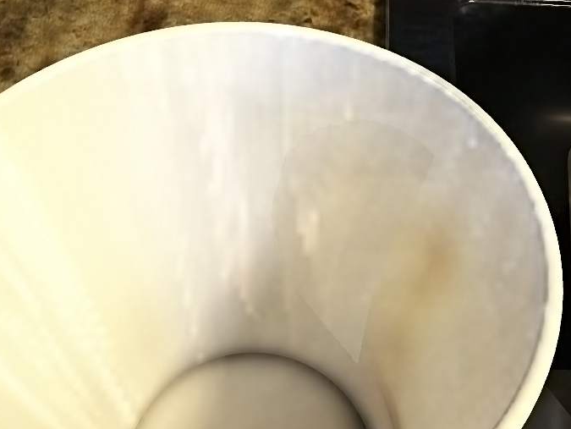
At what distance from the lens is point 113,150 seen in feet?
0.41

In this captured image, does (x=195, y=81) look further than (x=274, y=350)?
No

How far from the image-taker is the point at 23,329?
4.66 inches

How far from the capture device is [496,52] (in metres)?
0.30

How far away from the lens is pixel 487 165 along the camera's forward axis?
0.332 ft

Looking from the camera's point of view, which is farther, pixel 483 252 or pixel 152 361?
pixel 152 361

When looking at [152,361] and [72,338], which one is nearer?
[72,338]

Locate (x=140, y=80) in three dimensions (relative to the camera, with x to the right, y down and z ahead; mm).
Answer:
(-25, -23, 118)

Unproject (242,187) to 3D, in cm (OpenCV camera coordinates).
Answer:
(-0.9, -0.6, 14.1)

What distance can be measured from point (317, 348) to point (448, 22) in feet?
0.62

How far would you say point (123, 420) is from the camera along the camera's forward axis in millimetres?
165

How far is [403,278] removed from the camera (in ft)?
0.43

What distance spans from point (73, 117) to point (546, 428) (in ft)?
0.28

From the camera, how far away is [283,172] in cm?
13.7

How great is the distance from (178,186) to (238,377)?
0.07 m

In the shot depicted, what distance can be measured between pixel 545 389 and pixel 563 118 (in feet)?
0.74

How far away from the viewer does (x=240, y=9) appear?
33.2 centimetres
